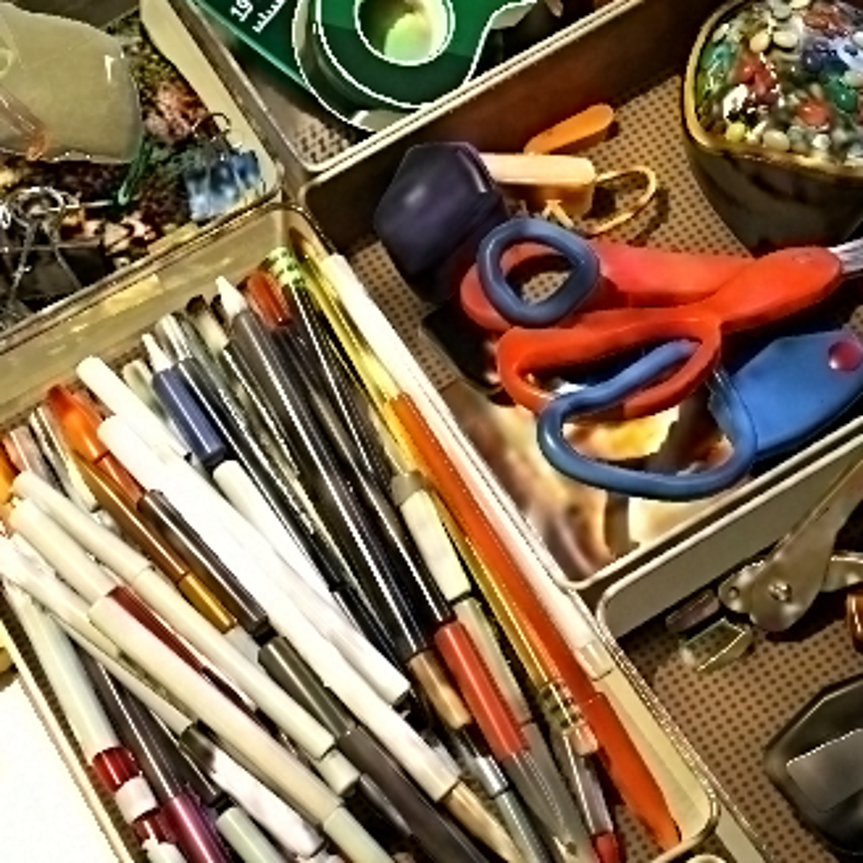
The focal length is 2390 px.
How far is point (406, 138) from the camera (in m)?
0.750
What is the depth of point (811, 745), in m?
0.666
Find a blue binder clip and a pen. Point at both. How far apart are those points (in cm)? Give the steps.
Blue binder clip: pixel (206, 193), depth ≈ 76.3 cm
Pen: pixel (322, 367), depth ≈ 72.1 cm
Offset in the image plane ≈ 6.3 cm
Depth offset = 76.3 - 72.1 = 4.2 cm
Straight-line distance = sqrt(offset in the image plane^2 + depth offset^2) = sqrt(6.3^2 + 4.2^2) = 7.6 cm
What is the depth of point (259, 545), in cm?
69.6
